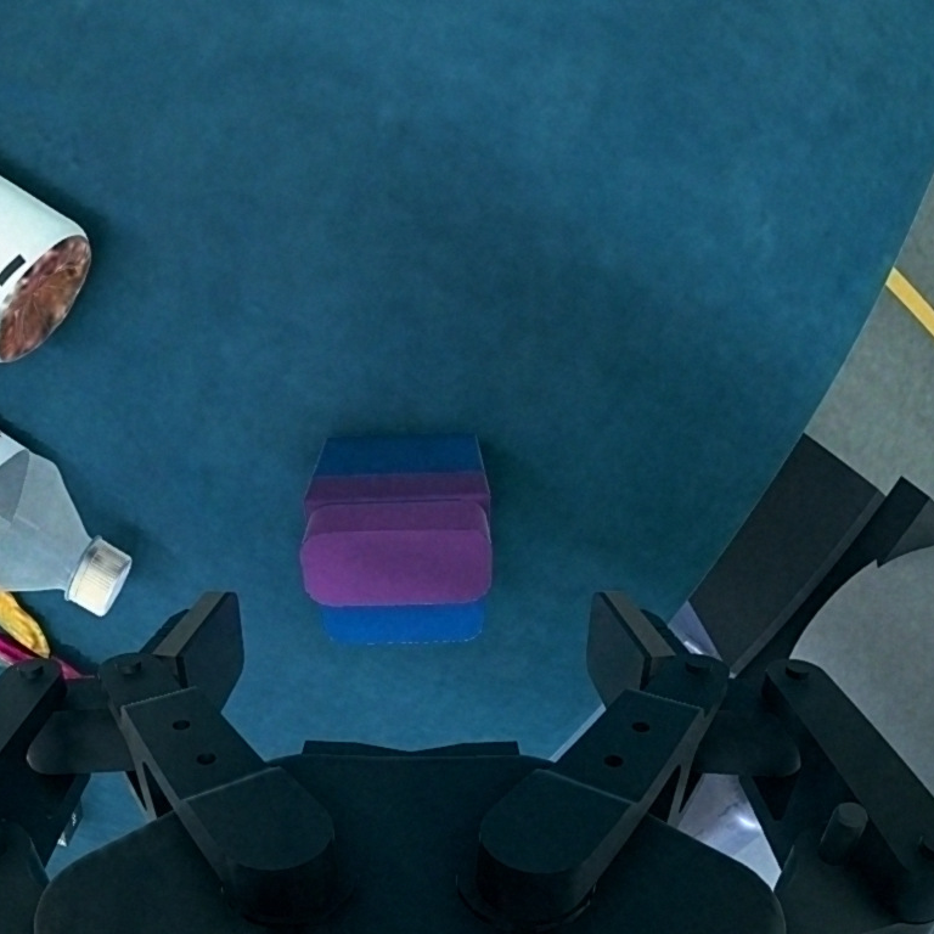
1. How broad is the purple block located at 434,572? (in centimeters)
approximately 6.0 centimeters
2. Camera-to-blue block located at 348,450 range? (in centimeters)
approximately 24.8 centimeters
